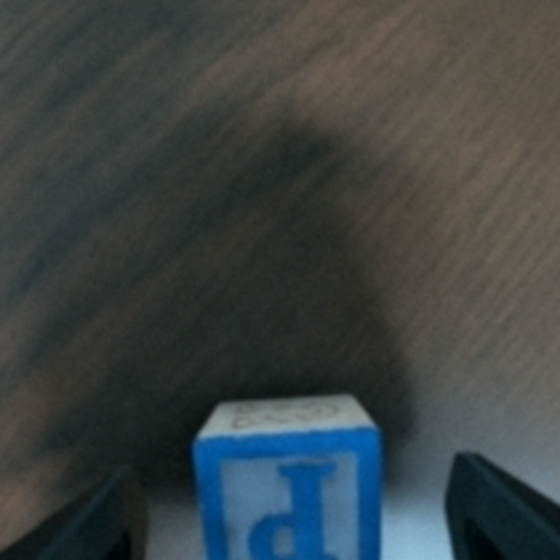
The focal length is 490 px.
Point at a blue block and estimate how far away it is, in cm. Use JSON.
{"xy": [273, 466], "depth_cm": 7.8}
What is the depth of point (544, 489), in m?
0.108
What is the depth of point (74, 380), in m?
0.108
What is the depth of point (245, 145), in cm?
10.4
